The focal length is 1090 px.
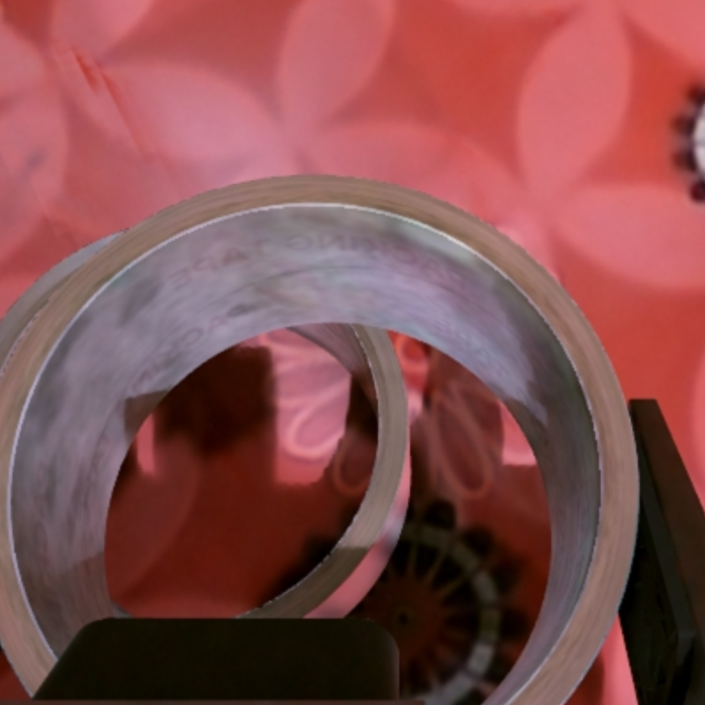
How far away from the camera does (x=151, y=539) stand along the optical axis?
0.252 meters

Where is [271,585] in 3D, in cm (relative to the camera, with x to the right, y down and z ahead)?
(-1.8, 5.3, 24.7)

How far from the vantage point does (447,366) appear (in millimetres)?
261

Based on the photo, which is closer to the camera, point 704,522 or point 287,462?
point 704,522

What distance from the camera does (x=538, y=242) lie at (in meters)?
0.269

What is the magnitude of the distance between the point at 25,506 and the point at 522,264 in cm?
7.4

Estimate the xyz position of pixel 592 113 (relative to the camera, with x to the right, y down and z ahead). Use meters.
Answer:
(0.062, -0.062, 0.279)

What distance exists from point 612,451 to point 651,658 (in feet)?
0.085

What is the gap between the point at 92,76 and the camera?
291 millimetres

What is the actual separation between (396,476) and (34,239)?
12.5 cm

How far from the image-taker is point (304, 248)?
0.543 ft

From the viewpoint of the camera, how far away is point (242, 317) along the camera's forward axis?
18.6 centimetres

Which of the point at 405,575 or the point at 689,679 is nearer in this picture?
the point at 689,679

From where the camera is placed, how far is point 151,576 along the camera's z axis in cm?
25.0

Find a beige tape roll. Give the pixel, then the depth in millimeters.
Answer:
(27, 532), 145 millimeters

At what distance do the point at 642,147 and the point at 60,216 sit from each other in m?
0.149

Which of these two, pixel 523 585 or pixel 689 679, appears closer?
pixel 689 679

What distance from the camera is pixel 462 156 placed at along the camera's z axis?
278 mm
